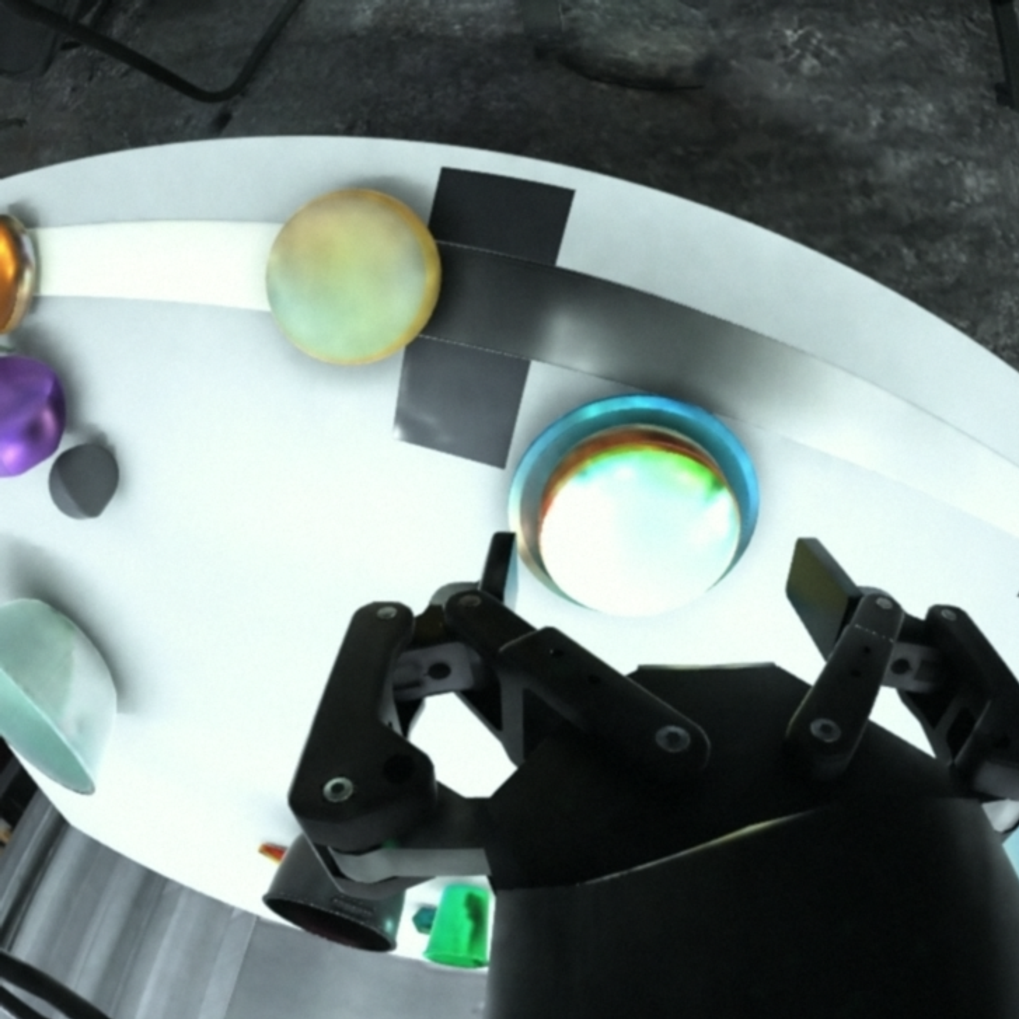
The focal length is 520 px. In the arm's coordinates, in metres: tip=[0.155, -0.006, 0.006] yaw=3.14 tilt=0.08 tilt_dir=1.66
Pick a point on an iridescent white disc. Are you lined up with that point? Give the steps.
Iridescent white disc: pixel (606, 545)
Spot straight below the gripper: (651, 528)
Offset right in the picture ≈ -0.016 m
Offset up in the picture ≈ -0.007 m
Picture right, in the arm's axes = (cos(yaw), sin(yaw)) = (cos(3.14), sin(3.14)) = (-1.000, 0.002)
Picture up, in the arm's axes = (-sin(yaw), cos(yaw)) = (-0.002, -1.000)
Move = offset right · picture right + offset up · picture up = -0.016 · (-1.000, 0.002) + (-0.007) · (-0.002, -1.000) = (0.016, 0.007) m
New position = tip + move = (0.155, -0.006) + (0.016, 0.007) = (0.171, 0.001) m
Length of the move = √(0.016² + 0.007²) = 0.017 m
Lined up (within 0.02 m)? 0.017 < 0.02, so yes
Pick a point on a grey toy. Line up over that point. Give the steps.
Grey toy: pixel (90, 468)
Spot straight below the gripper: (651, 528)
Offset right in the picture ≈ -0.260 m
Offset up in the picture ≈ 0.023 m
Picture right, in the arm's axes = (cos(yaw), sin(yaw)) = (cos(3.14), sin(3.14)) = (-1.000, 0.002)
Picture up, in the arm's axes = (-sin(yaw), cos(yaw)) = (-0.002, -1.000)
Move = offset right · picture right + offset up · picture up = -0.260 · (-1.000, 0.002) + 0.023 · (-0.002, -1.000) = (0.260, -0.024) m
New position = tip + move = (0.155, -0.006) + (0.260, -0.024) = (0.415, -0.030) m
Length of the move = √(0.260² + (-0.024)²) = 0.261 m
Already lined up (within 0.02 m)? 0.261 ≥ 0.02, so no
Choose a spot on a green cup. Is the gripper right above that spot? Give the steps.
Green cup: pixel (463, 921)
Spot straight below the gripper: (651, 528)
Offset right in the picture ≈ -0.112 m
Offset up in the picture ≈ -0.405 m
Picture right, in the arm's axes = (cos(yaw), sin(yaw)) = (cos(3.14), sin(3.14)) = (-1.000, 0.002)
Picture up, in the arm's axes = (-sin(yaw), cos(yaw)) = (-0.002, -1.000)
Move = offset right · picture right + offset up · picture up = -0.112 · (-1.000, 0.002) + (-0.405) · (-0.002, -1.000) = (0.113, 0.405) m
New position = tip + move = (0.155, -0.006) + (0.113, 0.405) = (0.268, 0.399) m
Length of the move = √(0.113² + 0.405²) = 0.420 m
Lined up (within 0.02 m)? 0.420 ≥ 0.02, so no
